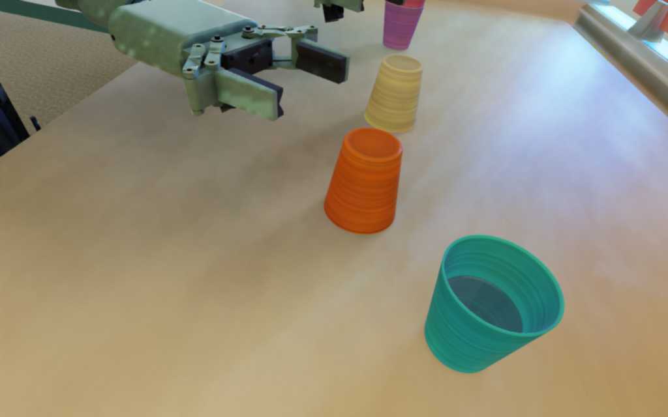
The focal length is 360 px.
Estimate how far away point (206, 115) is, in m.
0.49
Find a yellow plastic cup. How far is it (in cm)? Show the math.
Position in the image: (391, 115)
Endpoints: (372, 88), (419, 98)
Span in pixels = √((419 - 372)² + (98 - 88)²) = 48 px
Real span ≈ 6.5 cm
Depth = focal length · real span / span in pixels = 360 · 6.5 / 48 = 48.8 cm
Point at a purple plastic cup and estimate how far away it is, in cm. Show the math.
Position in the image: (404, 20)
Endpoints: (400, 50), (404, 7)
Span in pixels = √((404 - 400)² + (50 - 7)²) = 43 px
Real span ≈ 8.1 cm
Depth = focal length · real span / span in pixels = 360 · 8.1 / 43 = 67.8 cm
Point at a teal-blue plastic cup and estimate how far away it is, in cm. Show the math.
Position in the image: (490, 298)
Endpoints: (424, 331), (542, 262)
Span in pixels = √((542 - 424)² + (331 - 262)²) = 137 px
Real span ≈ 9.6 cm
Depth = focal length · real span / span in pixels = 360 · 9.6 / 137 = 25.2 cm
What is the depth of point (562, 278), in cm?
34.8
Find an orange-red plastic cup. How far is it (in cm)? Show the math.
Position in the image: (376, 189)
Endpoints: (352, 233), (384, 130)
Span in pixels = √((384 - 352)² + (233 - 130)²) = 108 px
Real span ≈ 10.4 cm
Depth = focal length · real span / span in pixels = 360 · 10.4 / 108 = 34.7 cm
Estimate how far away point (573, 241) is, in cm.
38.7
